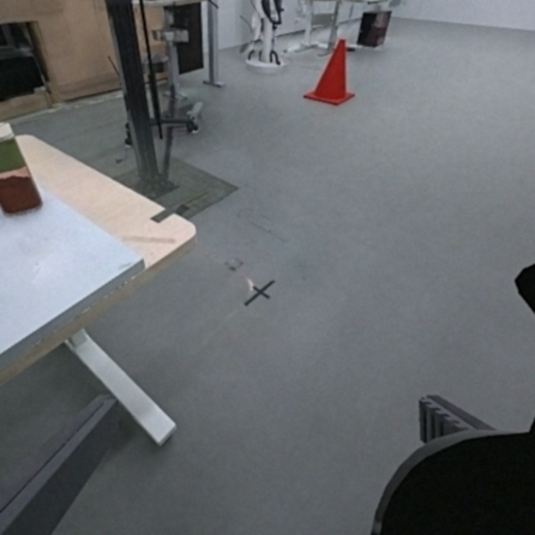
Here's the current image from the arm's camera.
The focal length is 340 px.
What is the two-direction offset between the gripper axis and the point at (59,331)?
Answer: It's 22.1 centimeters left and 3.2 centimeters down in the gripper's frame.
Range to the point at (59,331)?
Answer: That's 40.5 centimeters.
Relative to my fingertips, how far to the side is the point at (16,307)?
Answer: My estimate is 27.1 centimeters left.
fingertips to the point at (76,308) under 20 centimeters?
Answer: No.
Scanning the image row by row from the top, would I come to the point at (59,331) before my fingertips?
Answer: Yes.
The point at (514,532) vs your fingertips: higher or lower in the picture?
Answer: In the picture, the point at (514,532) appears lower than the fingertips.
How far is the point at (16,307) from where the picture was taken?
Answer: 40.2 centimeters or so.
